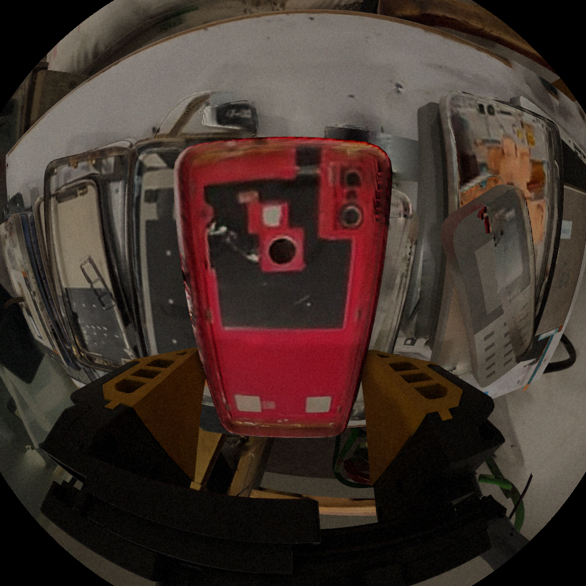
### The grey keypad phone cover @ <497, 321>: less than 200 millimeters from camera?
yes

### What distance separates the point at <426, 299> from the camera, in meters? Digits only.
0.118

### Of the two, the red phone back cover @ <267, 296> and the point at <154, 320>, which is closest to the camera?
red phone back cover @ <267, 296>

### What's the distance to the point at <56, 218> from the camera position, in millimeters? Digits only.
99

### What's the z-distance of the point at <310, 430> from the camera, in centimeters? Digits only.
13.4

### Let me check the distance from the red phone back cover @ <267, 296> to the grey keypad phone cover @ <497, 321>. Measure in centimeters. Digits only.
10.9

